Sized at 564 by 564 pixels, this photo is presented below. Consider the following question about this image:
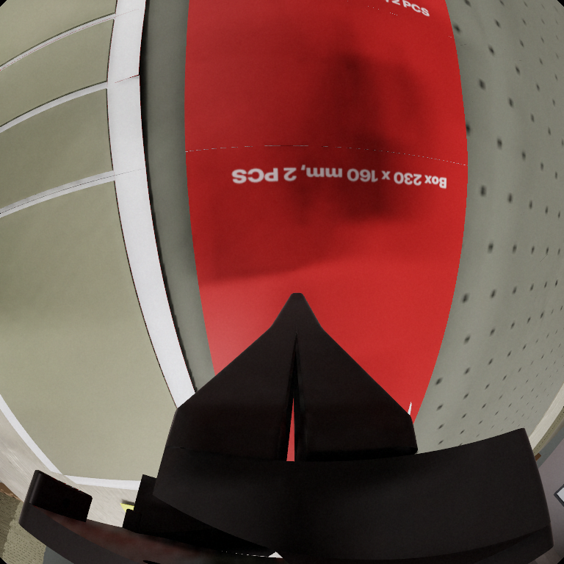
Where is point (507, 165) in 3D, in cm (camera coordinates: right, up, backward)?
(17.1, 8.8, -14.3)

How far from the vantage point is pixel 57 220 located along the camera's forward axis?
0.099 metres

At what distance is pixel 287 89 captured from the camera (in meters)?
0.102

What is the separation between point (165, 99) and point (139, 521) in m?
0.163

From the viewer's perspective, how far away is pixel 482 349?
0.668 ft

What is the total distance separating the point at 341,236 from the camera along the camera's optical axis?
0.130 m

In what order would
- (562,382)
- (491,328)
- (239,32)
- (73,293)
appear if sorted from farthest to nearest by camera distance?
(562,382) → (491,328) → (73,293) → (239,32)

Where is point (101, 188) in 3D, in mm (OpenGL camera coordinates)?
(-83, 43, -101)

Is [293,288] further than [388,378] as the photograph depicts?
No

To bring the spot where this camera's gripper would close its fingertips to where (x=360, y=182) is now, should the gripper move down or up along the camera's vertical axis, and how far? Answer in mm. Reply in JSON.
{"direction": "up", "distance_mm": 58}

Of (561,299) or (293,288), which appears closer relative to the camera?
(293,288)

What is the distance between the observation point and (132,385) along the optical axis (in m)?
0.139

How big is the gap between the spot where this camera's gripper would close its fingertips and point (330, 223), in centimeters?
4.3

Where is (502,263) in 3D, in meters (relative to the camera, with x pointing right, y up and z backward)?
(0.182, 0.015, -0.172)

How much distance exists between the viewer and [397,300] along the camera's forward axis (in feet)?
0.495

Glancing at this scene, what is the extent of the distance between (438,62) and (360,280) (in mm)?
145

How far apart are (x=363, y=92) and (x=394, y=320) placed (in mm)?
130

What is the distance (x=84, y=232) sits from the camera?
10.5 centimetres

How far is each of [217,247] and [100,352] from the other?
0.094 meters

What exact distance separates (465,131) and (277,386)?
0.176 m

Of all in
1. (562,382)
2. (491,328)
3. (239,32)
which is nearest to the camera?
(239,32)

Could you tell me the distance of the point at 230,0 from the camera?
0.078 meters

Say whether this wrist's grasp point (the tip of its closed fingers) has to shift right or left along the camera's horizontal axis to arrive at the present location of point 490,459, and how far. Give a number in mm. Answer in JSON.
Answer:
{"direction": "right", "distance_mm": 30}

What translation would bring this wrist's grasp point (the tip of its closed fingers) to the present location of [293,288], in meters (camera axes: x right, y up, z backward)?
(-0.001, 0.006, -0.020)

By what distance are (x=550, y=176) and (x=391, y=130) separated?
0.211 metres

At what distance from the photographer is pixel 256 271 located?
0.419 feet

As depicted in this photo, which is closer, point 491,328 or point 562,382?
point 491,328
